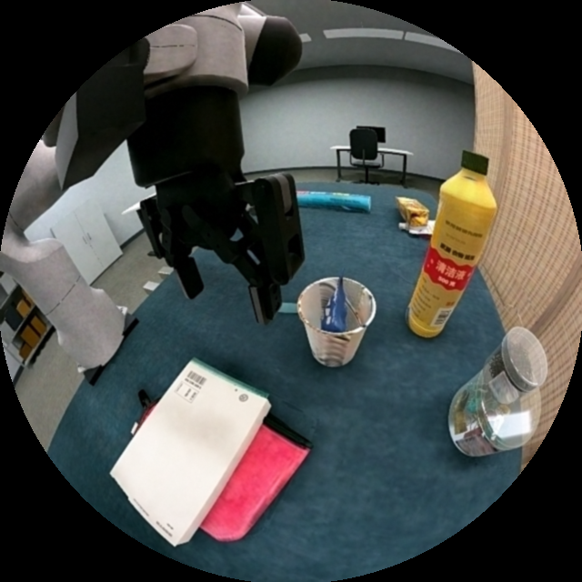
Q1. whether point (205, 416) is farther from the viewer than the yellow bottle at (457, 194)
A1. yes

Q2. whether the white box at (223, 423) is farther from the viewer than the small clear round container at (494, 372)
A2. yes

Q3. whether point (239, 195) is farther from the viewer than point (146, 215)
A3. no

Q4. whether point (282, 199) is farther from the viewer than point (339, 364)
A4. no

Q5. I'd like the distance from the camera to the clear plastic jar at (466, 426). Answer in millimetres. Just the number.
A5. 109

Q6. Depth estimate for point (463, 171), please. Answer in millimetres. Just the number.
A6. 112

Q7. Camera distance of point (277, 65)? Answer in millimetres. Just the number.
A7. 108

Q8. How far is the clear plastic jar at (466, 426) to the small clear round container at (494, 372)? Answer in millimetres. Just the number.
A8. 62

